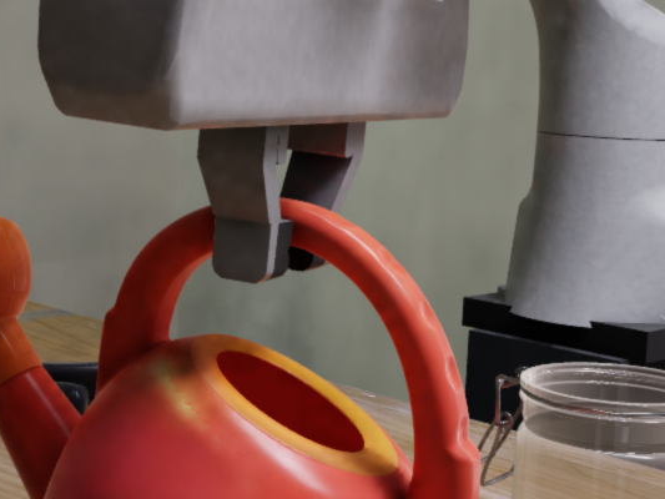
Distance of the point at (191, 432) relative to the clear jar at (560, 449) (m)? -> 0.224 metres
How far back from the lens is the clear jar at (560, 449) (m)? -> 0.593 metres
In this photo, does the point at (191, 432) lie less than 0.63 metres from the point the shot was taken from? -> Yep
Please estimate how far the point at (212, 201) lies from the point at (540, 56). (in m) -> 0.745 metres
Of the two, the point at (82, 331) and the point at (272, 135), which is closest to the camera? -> The point at (272, 135)
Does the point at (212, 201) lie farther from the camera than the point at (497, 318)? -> Nope
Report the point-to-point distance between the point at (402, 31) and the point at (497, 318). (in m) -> 0.710 metres
